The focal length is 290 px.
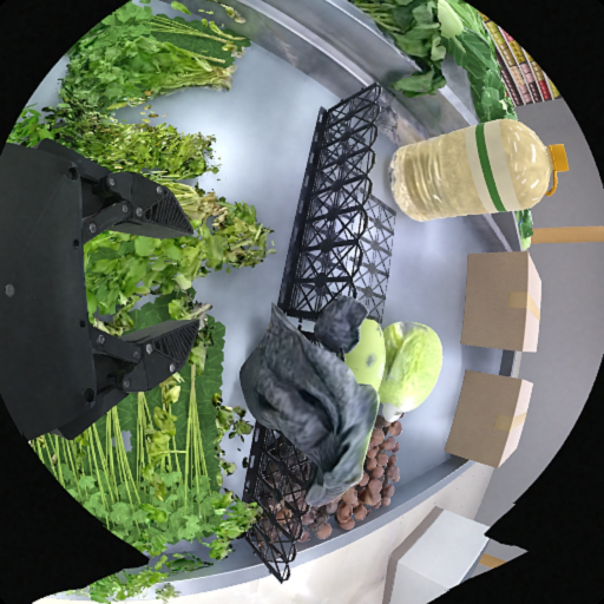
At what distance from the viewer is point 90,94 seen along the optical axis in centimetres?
19.5

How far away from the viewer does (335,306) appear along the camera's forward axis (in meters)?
0.302

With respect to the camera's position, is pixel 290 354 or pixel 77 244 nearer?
pixel 77 244

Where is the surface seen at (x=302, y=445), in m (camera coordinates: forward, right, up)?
(0.258, 0.001, -0.138)

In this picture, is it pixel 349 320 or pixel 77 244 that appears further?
pixel 349 320

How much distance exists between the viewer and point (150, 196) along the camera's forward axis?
12.9 cm

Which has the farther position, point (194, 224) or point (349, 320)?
point (349, 320)

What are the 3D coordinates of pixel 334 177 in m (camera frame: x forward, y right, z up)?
(0.442, 0.053, 0.202)

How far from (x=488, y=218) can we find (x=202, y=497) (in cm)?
100.1

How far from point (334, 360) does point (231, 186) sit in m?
0.241

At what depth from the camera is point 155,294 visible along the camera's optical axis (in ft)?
0.940

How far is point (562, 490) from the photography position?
0.009 metres

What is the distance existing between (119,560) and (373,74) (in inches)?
24.31

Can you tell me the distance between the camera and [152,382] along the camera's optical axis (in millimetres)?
126

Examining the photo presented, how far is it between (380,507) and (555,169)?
746 millimetres

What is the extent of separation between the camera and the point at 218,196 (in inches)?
12.93

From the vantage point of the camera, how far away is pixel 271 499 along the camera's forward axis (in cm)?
36.2
